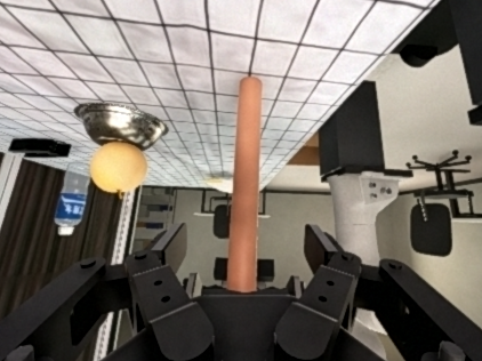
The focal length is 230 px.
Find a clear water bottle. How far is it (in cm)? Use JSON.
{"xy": [67, 197], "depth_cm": 63.2}
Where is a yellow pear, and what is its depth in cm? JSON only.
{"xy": [121, 163], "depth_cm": 31.5}
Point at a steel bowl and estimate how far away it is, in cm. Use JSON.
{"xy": [114, 117], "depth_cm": 31.8}
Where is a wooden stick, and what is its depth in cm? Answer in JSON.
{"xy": [243, 242], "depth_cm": 19.9}
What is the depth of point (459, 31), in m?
0.312
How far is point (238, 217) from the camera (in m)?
0.205
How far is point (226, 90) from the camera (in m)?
0.271
